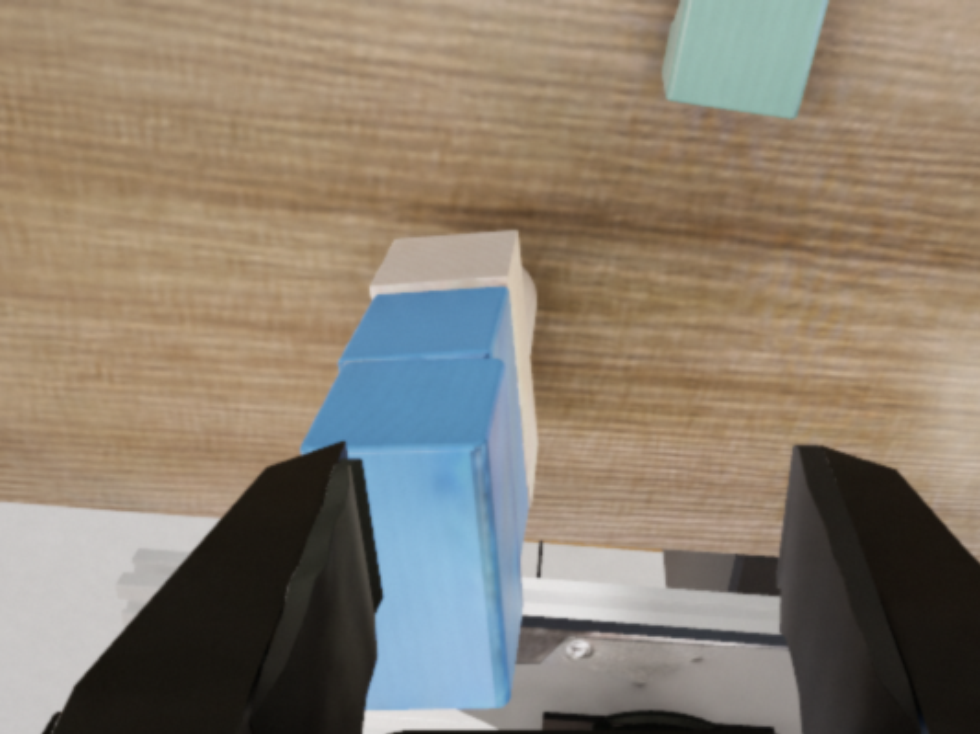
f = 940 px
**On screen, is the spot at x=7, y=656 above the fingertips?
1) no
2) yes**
1

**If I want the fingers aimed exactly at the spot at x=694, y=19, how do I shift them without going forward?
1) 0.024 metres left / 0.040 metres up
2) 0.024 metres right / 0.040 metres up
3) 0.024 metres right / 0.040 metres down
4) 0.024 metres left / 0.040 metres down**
2

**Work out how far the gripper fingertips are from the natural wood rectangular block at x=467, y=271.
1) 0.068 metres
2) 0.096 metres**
2

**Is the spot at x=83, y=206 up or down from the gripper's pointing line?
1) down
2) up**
1

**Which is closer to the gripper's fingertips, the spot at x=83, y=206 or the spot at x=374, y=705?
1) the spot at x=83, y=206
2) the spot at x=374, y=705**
2

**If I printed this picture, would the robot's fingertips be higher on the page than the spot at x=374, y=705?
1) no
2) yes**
2

